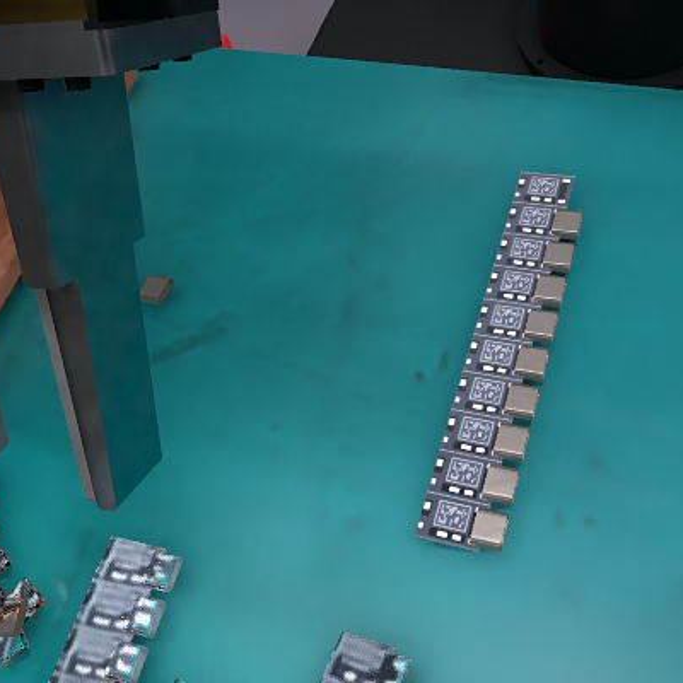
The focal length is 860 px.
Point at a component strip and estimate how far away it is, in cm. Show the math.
Position in the image: (130, 588)
Edge pixels: (82, 605), (153, 635)
Size in pixels = √((153 - 82)² + (635 - 605)²) = 77 px
Physical size ≈ 1.9 cm
Distance from the camera = focal length × physical size / size in pixels = 860 × 1.9 / 77 = 21.2 cm
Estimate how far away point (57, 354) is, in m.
0.157
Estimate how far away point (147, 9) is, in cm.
13.6
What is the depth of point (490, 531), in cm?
19.0
